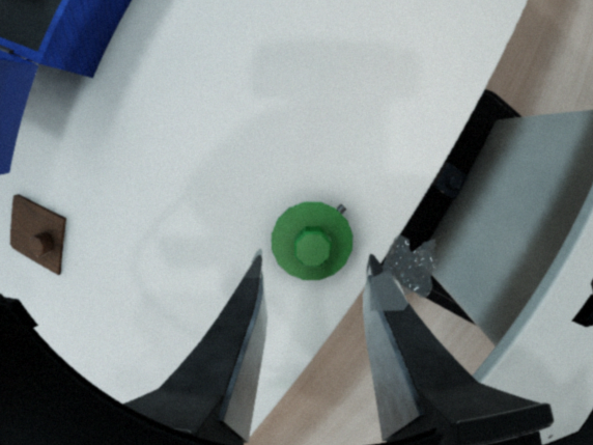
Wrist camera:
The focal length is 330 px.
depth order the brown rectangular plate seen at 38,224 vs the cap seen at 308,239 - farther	The brown rectangular plate
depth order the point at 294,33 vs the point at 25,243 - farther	The point at 25,243
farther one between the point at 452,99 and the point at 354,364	The point at 354,364
